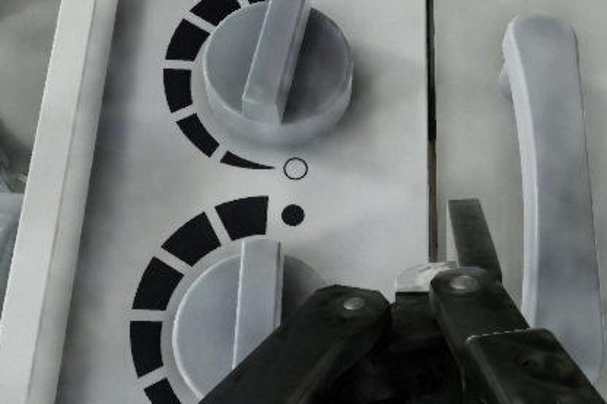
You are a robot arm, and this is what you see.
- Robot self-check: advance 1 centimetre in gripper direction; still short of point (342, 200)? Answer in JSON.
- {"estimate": true}
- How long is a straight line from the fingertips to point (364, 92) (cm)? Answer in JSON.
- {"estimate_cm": 7.3}
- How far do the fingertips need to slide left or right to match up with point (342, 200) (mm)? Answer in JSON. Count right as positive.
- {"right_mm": -50}
